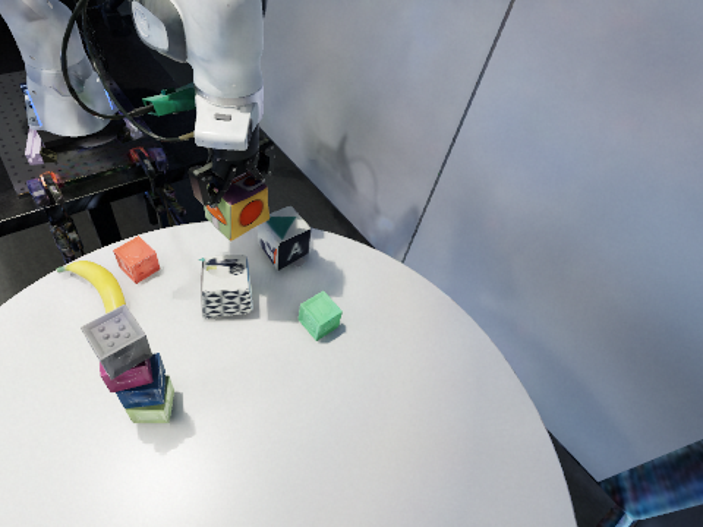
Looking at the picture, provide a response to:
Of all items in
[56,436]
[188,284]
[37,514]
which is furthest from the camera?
[188,284]

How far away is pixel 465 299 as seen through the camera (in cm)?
162.2

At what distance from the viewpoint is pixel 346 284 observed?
875mm

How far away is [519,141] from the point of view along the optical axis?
1208 millimetres

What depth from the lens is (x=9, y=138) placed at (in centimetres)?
91.0

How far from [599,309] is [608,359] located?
0.153 meters

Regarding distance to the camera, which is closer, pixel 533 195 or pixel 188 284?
pixel 188 284

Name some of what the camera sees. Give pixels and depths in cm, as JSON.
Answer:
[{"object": "yellow banana", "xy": [109, 284], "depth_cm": 73.7}, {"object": "dark blue cube", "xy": [157, 368], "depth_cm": 59.1}, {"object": "lime green cube", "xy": [134, 415], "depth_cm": 62.0}, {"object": "black-and-white toy cube", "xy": [224, 281], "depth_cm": 73.0}, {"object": "grey cube", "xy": [110, 331], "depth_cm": 50.5}, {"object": "multicolored toy cube", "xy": [240, 202], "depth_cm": 66.8}]

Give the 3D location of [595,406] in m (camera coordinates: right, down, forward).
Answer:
(0.719, 0.423, 1.360)

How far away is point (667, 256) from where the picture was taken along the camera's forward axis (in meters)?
1.041

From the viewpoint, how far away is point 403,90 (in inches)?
57.23

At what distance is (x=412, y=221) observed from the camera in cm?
168.0

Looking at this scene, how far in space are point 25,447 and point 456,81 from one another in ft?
4.227

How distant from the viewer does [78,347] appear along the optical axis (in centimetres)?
69.6

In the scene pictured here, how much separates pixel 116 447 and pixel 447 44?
1247 mm

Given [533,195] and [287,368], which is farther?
[533,195]

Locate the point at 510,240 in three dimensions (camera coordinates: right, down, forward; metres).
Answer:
(0.474, -0.068, 1.361)

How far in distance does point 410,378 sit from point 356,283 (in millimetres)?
214
